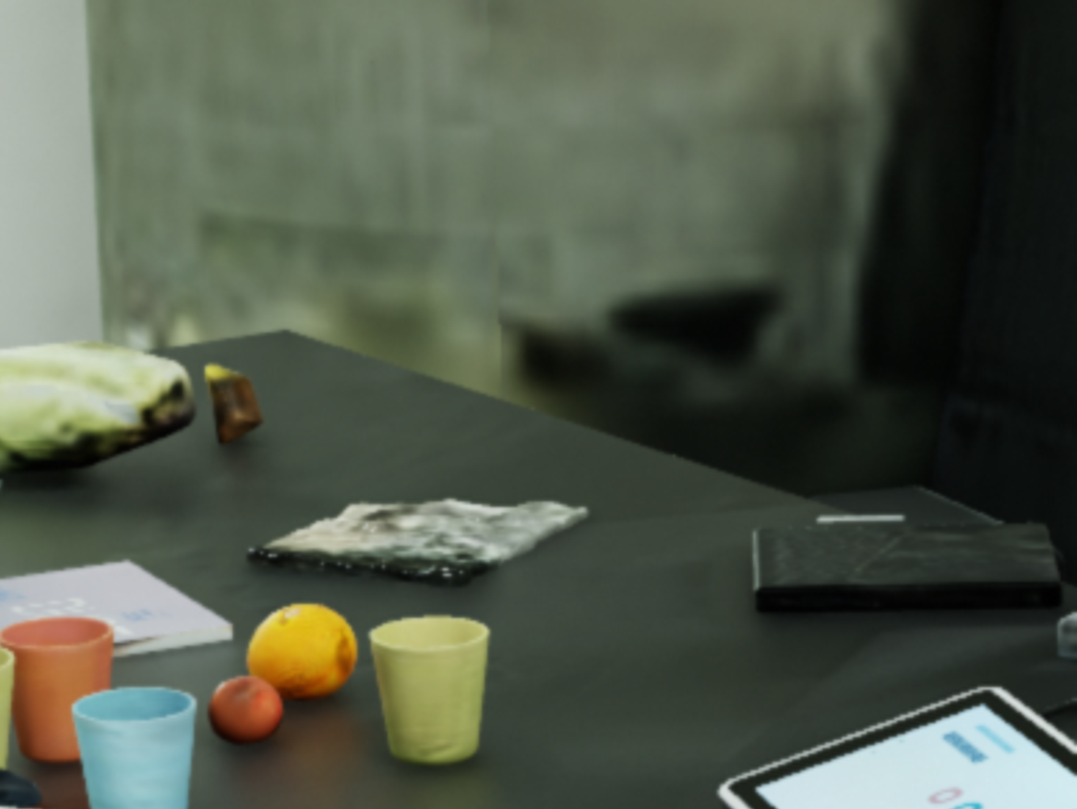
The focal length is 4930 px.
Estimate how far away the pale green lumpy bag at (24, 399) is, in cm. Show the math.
Physical span ≈ 10.3 cm
Edge pixels: (19, 346), (32, 470)
Apparent span = √((32 − 19)² + (470 − 346)²) = 125 px
Depth = focal length × physical span / apparent span = 4930 × 10.3 / 125 = 406.2 cm
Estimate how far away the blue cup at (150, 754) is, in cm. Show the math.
Physical span ≈ 6.9 cm
Edge pixels: (80, 749), (190, 758)
Apparent span = √((190 − 80)² + (758 − 749)²) = 110 px
Depth = focal length × physical span / apparent span = 4930 × 6.9 / 110 = 309.2 cm
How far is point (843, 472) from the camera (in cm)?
495.3
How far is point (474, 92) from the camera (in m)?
4.916
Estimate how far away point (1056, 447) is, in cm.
475.3
